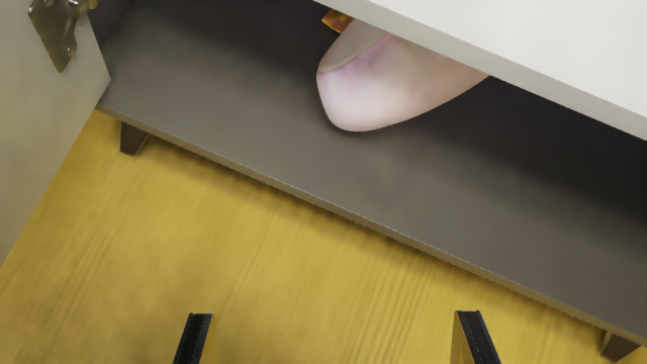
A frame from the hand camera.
point (489, 23) / point (104, 55) distance (centimeters): 31.7
real distance point (614, 272) to point (467, 322) (centimeters): 34.9
point (454, 55) → point (604, 274) length (centimeters): 26.4
point (413, 62)/point (604, 274) farther from lens: point (604, 274)
point (454, 55) distance to camera (centimeters): 27.9
